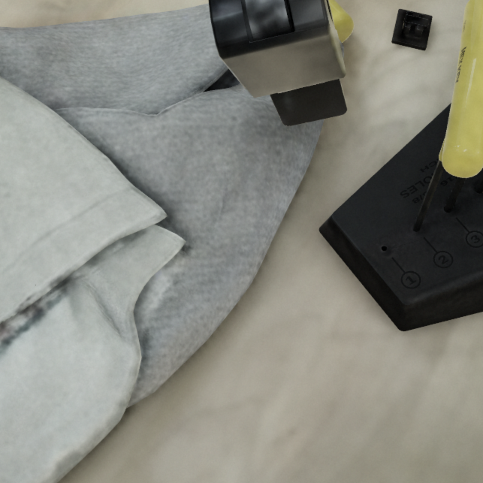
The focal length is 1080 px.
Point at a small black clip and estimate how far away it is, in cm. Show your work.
Location: (404, 34)
Endpoints: (395, 25), (429, 33)
Span in pixels = √((429 − 395)² + (33 − 25)²) = 35 px
Real span ≈ 1.7 cm
Distance from the camera = focal length × real span / span in pixels = 1080 × 1.7 / 35 = 52.5 cm
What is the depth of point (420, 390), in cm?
41.3
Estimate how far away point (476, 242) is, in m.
0.430
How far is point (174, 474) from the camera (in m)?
0.388
